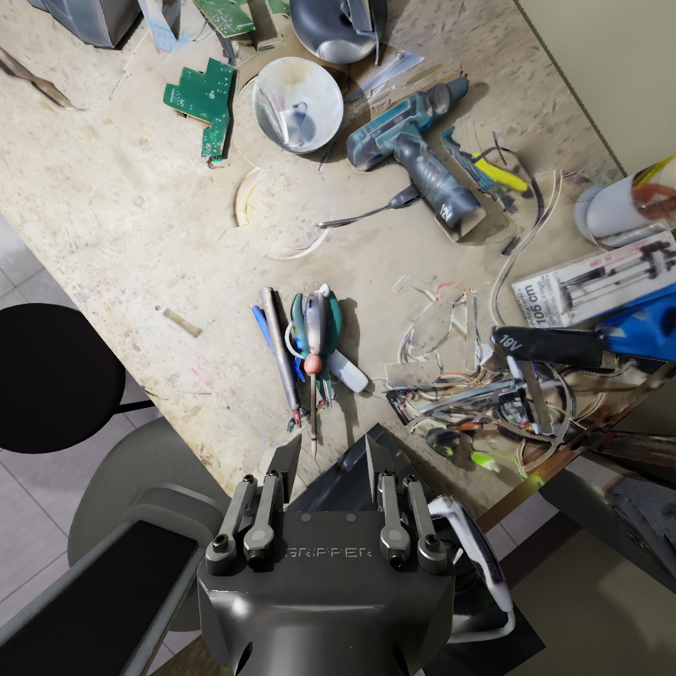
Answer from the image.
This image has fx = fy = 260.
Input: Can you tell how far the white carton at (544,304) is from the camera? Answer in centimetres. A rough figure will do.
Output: 36
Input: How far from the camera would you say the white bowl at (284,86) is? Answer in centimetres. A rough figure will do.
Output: 35
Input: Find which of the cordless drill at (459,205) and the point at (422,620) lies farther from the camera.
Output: cordless drill at (459,205)
